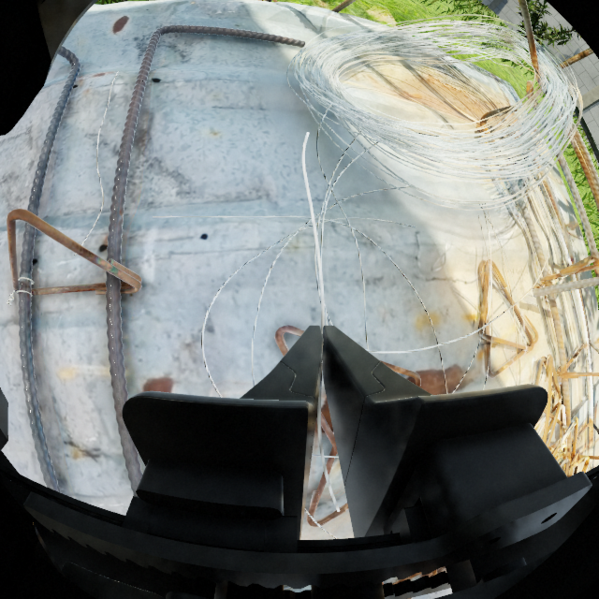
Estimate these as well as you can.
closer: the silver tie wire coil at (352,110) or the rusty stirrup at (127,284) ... rusty stirrup
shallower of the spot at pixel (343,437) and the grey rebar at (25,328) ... spot at pixel (343,437)
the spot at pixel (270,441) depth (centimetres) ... 4.0
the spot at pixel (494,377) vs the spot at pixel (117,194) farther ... spot at pixel (494,377)
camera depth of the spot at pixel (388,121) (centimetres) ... 22.9
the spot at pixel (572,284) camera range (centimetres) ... 25.8
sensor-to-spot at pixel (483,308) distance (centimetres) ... 29.1
